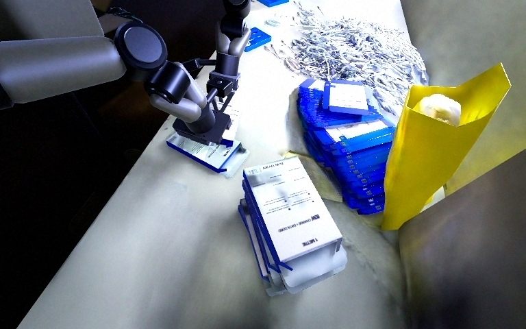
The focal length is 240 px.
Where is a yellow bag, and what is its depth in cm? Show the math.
Location: (416, 169)
Edge pixels: (399, 119), (462, 161)
Apparent size = sqrt((462 - 399)^2 + (161 - 119)^2) = 76 px
Real size ≈ 13.6 cm
Distance = focal length * real size / apparent size = 240 * 13.6 / 76 = 42.9 cm
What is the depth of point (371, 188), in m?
0.55
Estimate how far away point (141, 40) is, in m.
0.31
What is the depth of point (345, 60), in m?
0.79
